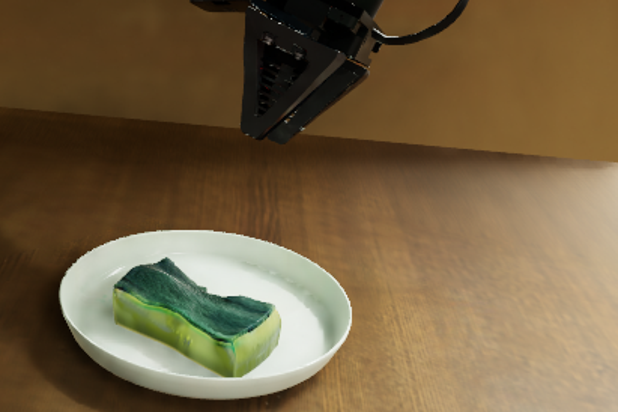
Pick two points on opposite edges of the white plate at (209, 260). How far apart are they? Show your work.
Real span ≈ 18.2 cm
Opposite edges: (63, 315), (351, 315)
Span in the image = 351 − 63 = 288 px
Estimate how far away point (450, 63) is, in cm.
90.7
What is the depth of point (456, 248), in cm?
72.0
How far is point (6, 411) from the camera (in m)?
0.488
